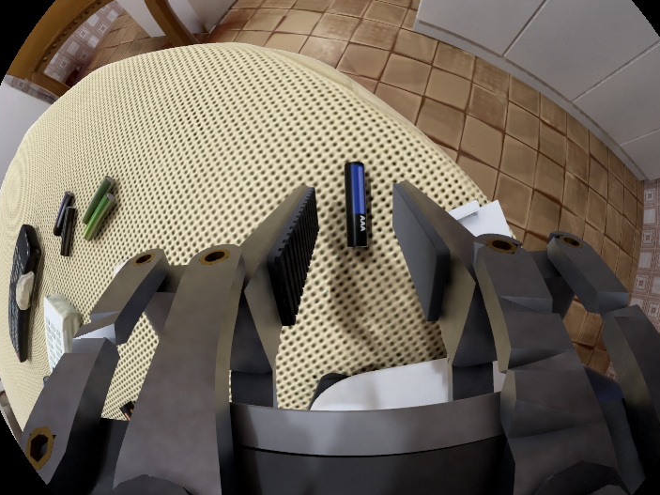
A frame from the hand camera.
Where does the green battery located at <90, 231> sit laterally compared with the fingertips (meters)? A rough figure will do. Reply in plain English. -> Something like 0.20 meters to the left.
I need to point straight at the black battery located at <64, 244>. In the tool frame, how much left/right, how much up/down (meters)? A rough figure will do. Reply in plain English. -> Move the gripper 0.25 meters to the left and 0.02 meters down.
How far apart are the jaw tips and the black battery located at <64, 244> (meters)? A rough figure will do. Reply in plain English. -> 0.25 meters.
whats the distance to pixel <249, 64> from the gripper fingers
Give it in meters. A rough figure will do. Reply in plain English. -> That's about 0.13 meters.
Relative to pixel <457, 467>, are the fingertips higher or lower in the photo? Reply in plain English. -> In the photo, the fingertips appear higher than pixel <457, 467>.
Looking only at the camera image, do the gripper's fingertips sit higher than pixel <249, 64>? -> No.
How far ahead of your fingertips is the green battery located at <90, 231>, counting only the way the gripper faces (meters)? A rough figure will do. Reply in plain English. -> 0.01 meters.
